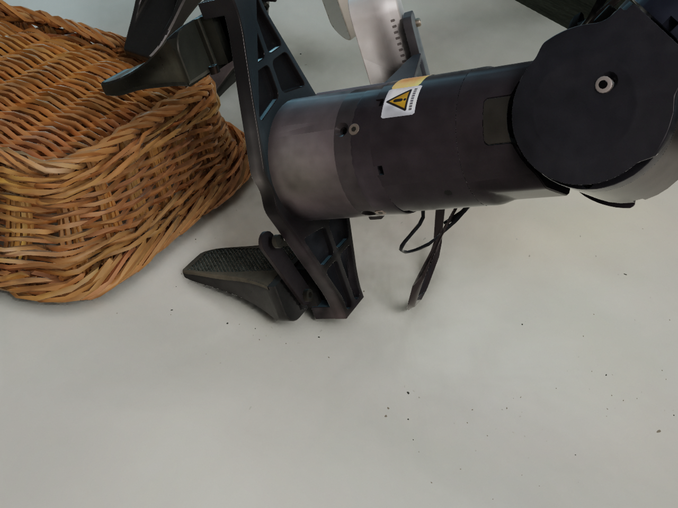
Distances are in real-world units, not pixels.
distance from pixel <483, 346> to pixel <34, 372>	0.218 m
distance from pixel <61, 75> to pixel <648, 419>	0.376 m
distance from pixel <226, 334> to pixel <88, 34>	0.240 m
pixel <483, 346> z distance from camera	0.461 m
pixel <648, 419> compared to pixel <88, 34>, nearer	pixel <648, 419>
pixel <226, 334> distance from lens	0.454 m
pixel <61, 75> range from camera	0.539 m
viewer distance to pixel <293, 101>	0.413 m
